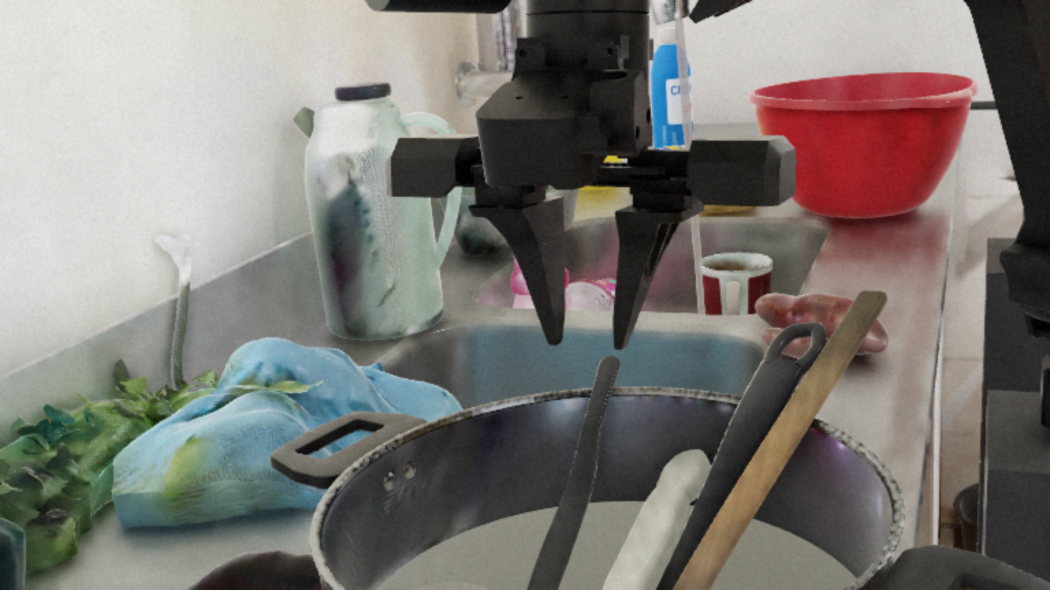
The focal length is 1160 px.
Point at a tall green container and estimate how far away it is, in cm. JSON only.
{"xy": [388, 295], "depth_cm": 107.4}
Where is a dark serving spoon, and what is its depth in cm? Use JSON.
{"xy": [580, 471], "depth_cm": 56.2}
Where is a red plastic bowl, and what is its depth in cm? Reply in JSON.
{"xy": [864, 142], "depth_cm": 130.5}
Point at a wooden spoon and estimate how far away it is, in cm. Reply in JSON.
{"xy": [808, 389], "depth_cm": 54.8}
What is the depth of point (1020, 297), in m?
0.75
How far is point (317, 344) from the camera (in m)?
1.09
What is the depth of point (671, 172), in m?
0.53
